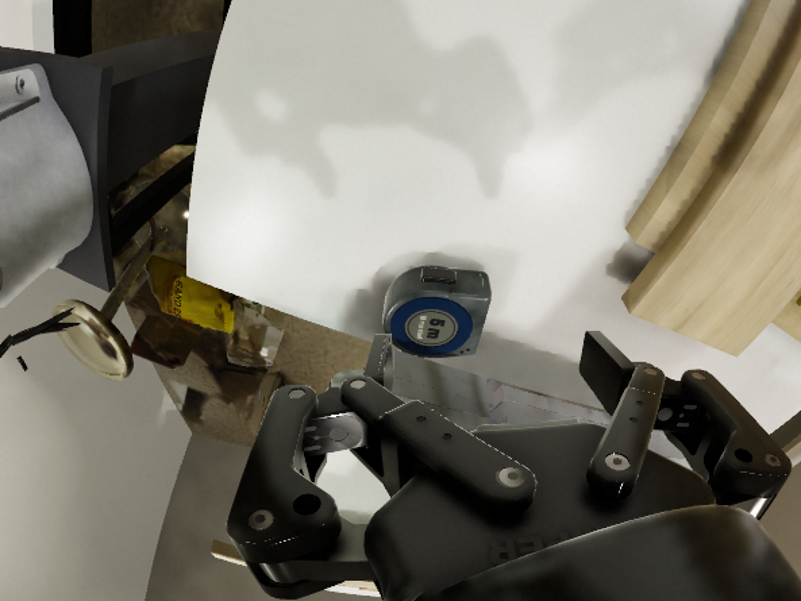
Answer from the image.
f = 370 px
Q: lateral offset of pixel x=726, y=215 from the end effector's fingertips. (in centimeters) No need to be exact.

16 cm to the right, more or less.

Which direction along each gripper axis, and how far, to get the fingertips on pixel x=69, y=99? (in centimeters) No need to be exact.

Shift 27 cm to the left, 16 cm up and 3 cm forward.

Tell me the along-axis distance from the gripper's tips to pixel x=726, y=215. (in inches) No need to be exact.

That'd be 1 in.

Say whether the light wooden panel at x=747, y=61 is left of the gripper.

nope

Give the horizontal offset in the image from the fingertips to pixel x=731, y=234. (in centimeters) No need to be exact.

Best guess: 17 cm to the right.

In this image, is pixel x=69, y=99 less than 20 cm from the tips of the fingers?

nope

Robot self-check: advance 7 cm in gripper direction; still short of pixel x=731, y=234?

nope

